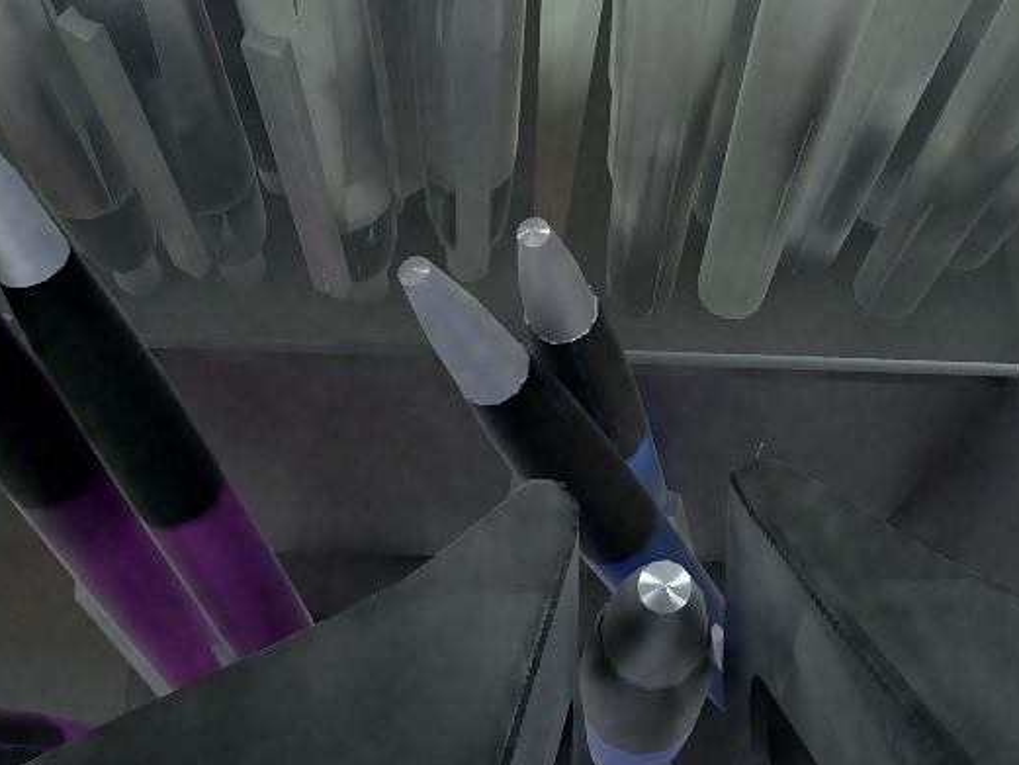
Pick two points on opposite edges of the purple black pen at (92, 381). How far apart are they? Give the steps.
Actual size ≈ 1.0 cm
Opposite edges: (62, 400), (148, 348)
Size in pixels = √((148 - 62)² + (400 - 348)²) = 100 px
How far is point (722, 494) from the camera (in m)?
0.232
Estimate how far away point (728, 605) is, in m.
0.105
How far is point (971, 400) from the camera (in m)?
0.197
